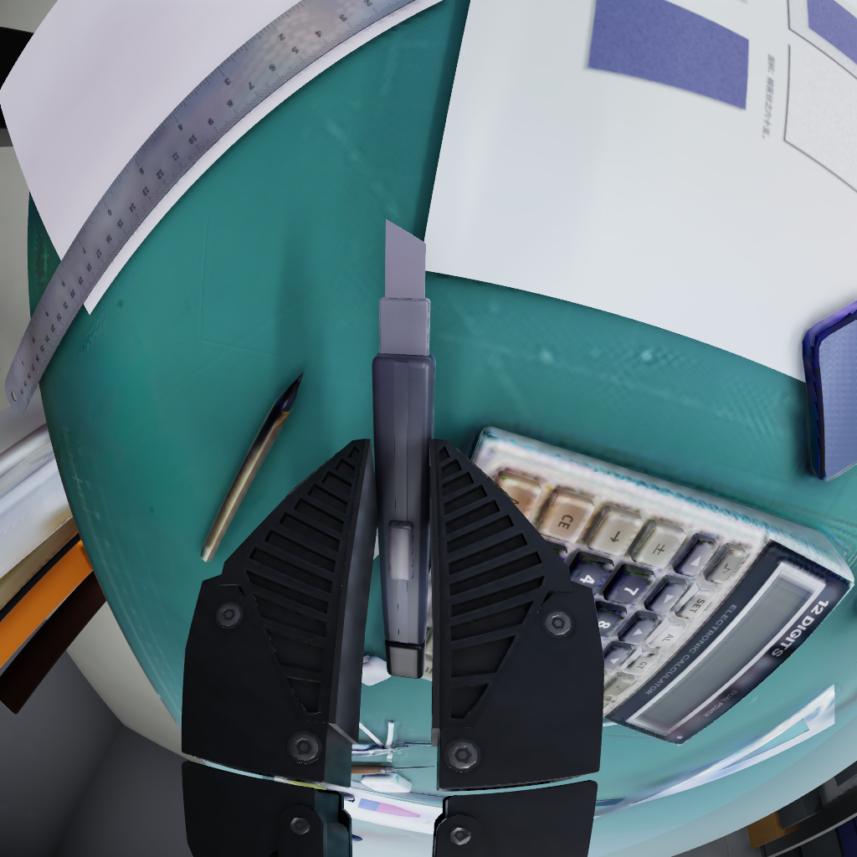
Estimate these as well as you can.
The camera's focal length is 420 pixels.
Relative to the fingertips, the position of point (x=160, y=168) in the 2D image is higher.
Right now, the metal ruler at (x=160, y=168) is 15.1 cm from the gripper tips.
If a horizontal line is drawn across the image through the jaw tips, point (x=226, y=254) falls above it.
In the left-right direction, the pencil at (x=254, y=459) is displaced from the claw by 6.6 cm to the left.
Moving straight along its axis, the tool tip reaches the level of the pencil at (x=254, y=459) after 4.5 cm.
